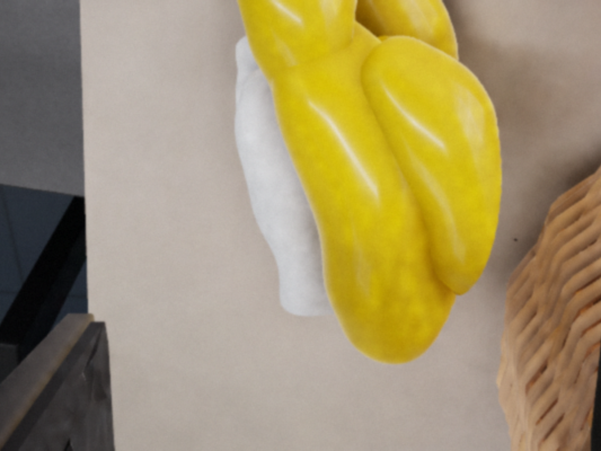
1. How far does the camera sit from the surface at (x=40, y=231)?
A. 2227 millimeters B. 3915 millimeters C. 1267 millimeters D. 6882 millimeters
C
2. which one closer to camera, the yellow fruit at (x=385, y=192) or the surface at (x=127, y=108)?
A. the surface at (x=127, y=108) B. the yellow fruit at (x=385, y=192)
B
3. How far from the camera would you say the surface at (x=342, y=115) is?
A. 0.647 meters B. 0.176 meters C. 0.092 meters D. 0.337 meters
B
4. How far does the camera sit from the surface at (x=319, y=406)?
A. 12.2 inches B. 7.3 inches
A
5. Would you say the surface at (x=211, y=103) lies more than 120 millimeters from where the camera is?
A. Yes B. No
A
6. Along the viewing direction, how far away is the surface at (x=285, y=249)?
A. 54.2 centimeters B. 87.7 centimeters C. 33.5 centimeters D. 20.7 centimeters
D
